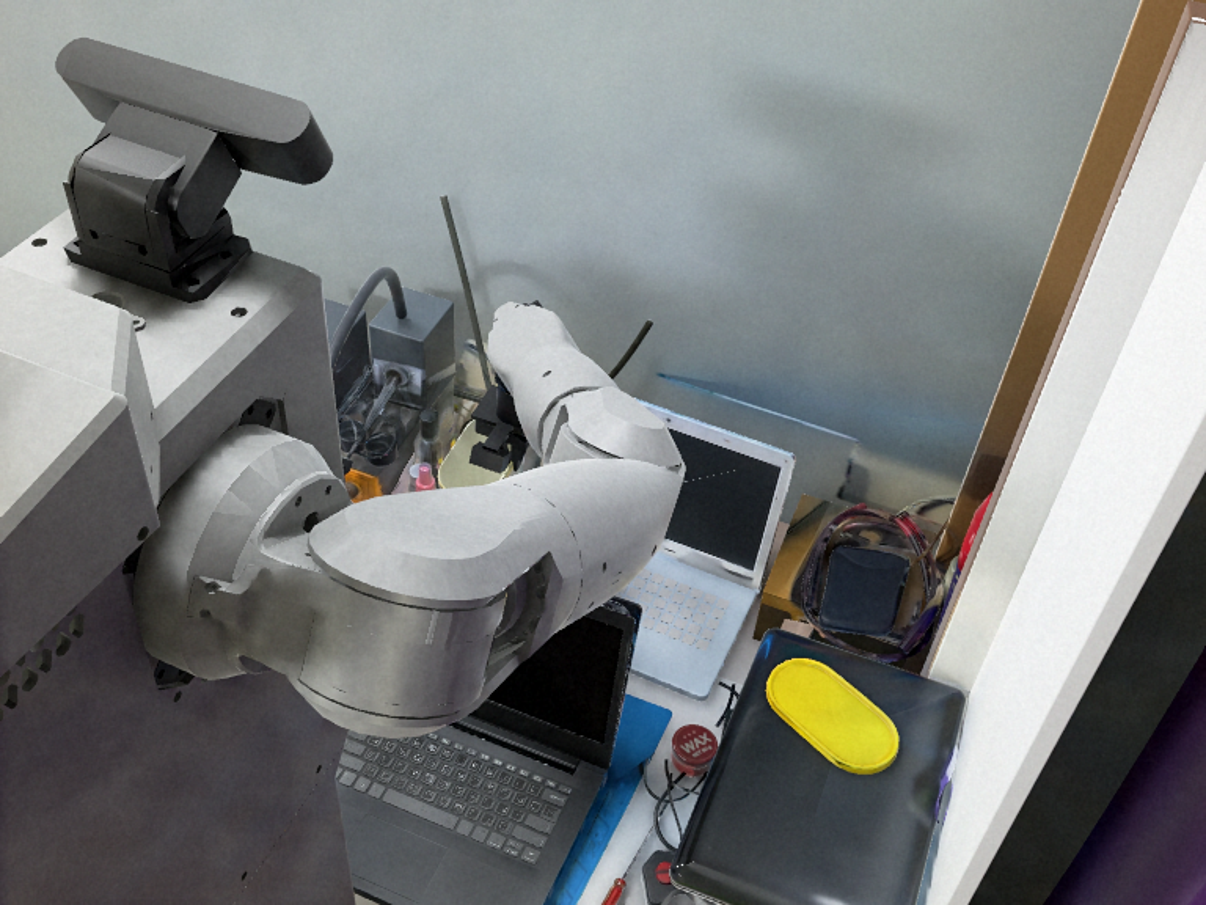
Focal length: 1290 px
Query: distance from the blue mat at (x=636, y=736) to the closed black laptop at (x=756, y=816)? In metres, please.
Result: 0.27 meters.
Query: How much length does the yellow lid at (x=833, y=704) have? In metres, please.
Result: 0.17 meters.
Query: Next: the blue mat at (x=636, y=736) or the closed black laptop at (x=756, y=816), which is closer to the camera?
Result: The closed black laptop.
